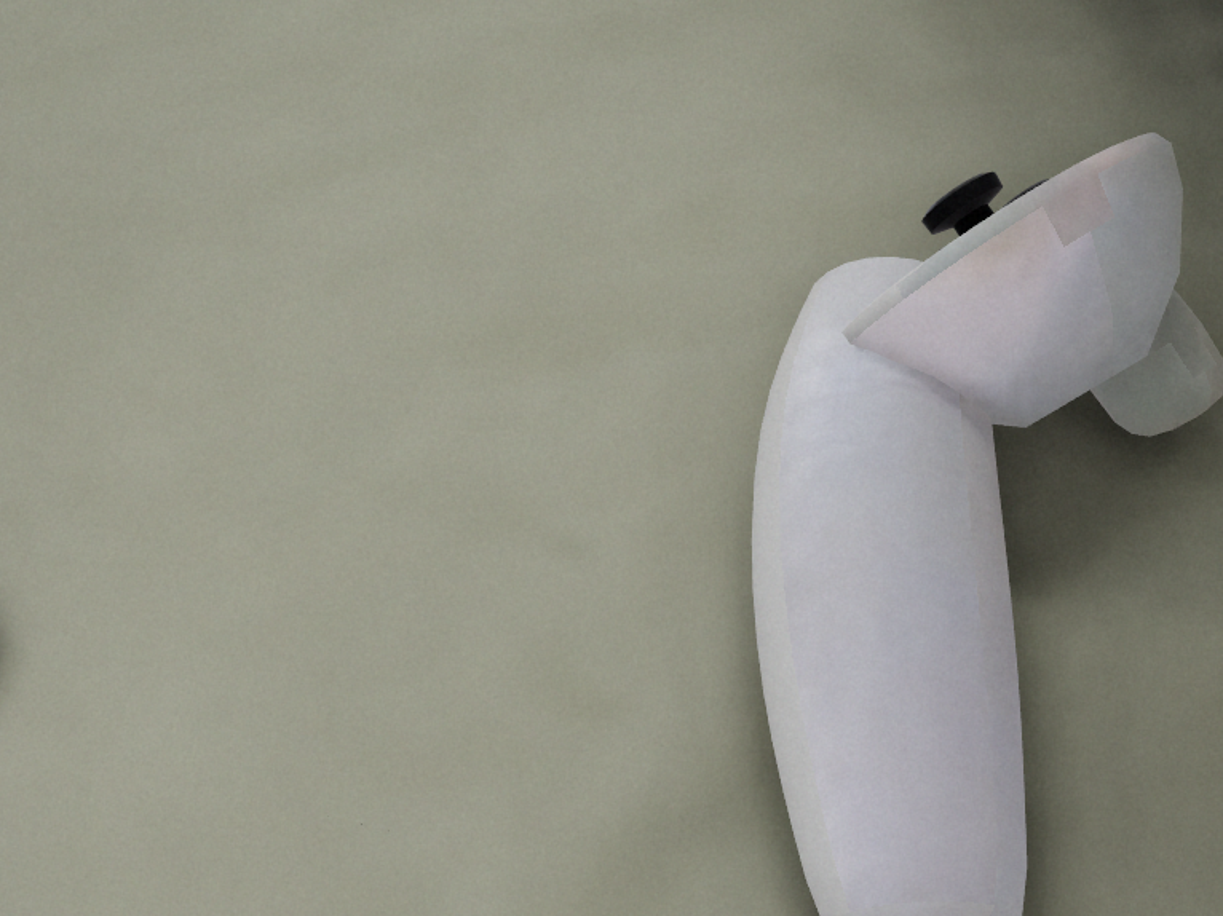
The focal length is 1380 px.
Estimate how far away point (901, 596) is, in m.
0.18
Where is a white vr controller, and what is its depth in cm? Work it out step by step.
Location: (1094, 262)
Edge pixels: (807, 882), (1084, 159)
Apparent span = sqrt((1084 - 807)^2 + (882 - 159)^2) = 774 px
Physical span ≈ 10.3 cm
Distance = focal length * physical span / apparent span = 1380 * 10.3 / 774 = 18.4 cm
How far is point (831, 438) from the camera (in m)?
0.20
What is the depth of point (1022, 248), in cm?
18.5
